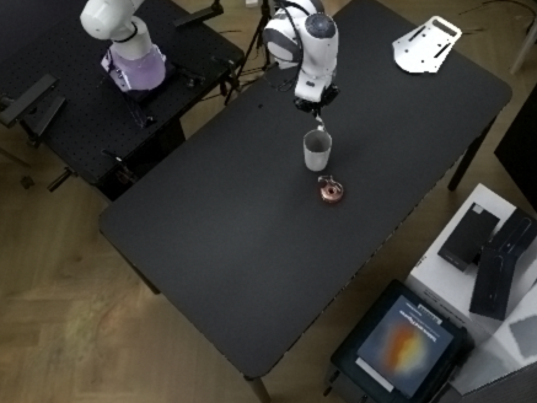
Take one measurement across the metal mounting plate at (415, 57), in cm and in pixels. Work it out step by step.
True span: about 16.8 cm
Edges: (406, 34), (444, 59)
Span in pixels = sqrt((444 - 406)^2 + (59 - 34)^2) = 45 px
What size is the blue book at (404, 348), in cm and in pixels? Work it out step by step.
True span: about 24.0 cm
Edges: (382, 376), (429, 317)
Span in pixels = sqrt((429 - 382)^2 + (376 - 317)^2) = 75 px
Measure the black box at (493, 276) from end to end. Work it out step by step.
True span: about 20.1 cm
Edges: (486, 316), (499, 250)
Span in pixels = sqrt((499 - 486)^2 + (316 - 250)^2) = 67 px
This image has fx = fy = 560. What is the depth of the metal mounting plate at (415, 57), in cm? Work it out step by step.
Depth = focal length * true span / span in pixels = 560 * 16.8 / 45 = 209.1 cm
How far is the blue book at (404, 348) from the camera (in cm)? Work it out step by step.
Depth = focal length * true span / span in pixels = 560 * 24.0 / 75 = 179.2 cm
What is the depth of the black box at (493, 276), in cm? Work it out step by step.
Depth = focal length * true span / span in pixels = 560 * 20.1 / 67 = 168.0 cm
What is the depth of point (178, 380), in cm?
219.0
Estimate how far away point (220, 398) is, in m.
2.157
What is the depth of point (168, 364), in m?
2.218
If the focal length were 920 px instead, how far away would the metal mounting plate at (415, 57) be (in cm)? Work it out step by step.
Depth = focal length * true span / span in pixels = 920 * 16.8 / 45 = 343.5 cm
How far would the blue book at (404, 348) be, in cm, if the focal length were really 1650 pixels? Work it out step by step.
Depth = focal length * true span / span in pixels = 1650 * 24.0 / 75 = 528.0 cm
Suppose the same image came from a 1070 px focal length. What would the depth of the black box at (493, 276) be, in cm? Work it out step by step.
Depth = focal length * true span / span in pixels = 1070 * 20.1 / 67 = 321.0 cm
